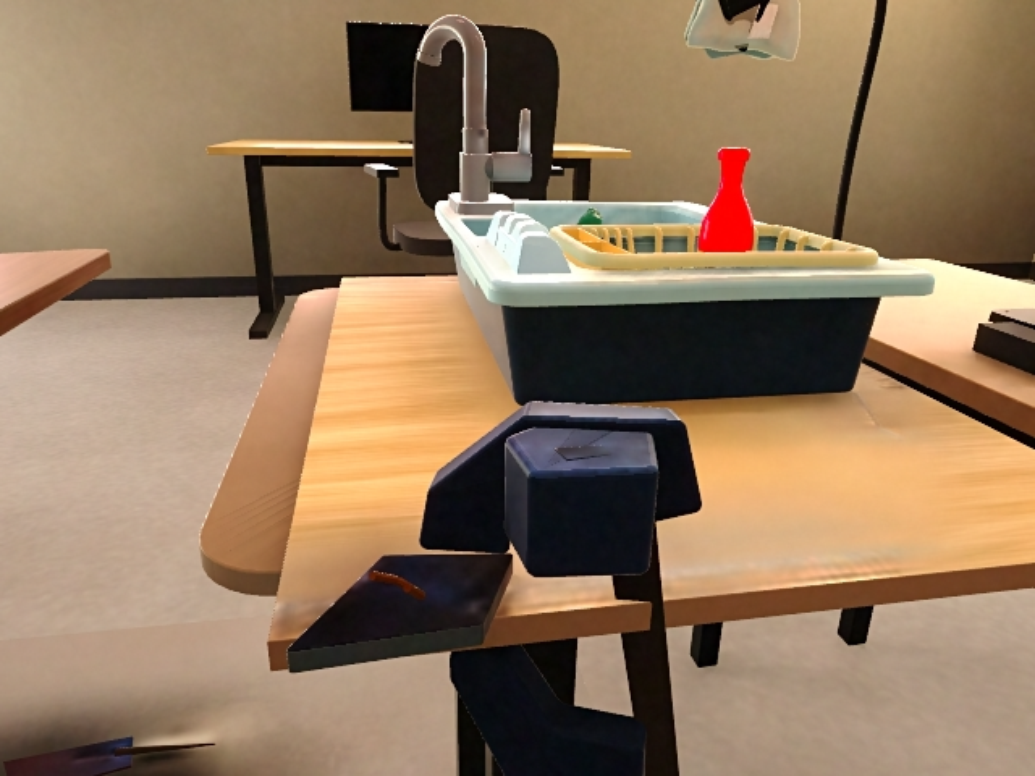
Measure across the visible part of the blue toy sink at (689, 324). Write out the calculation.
Real size ~ 30.4 cm
Opposite edges: (456, 268), (860, 365)
Size in pixels = sqrt((860 - 456)**2 + (365 - 268)**2) = 415 px
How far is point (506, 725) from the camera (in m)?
0.288
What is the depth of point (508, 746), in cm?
29.2
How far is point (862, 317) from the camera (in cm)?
45.7
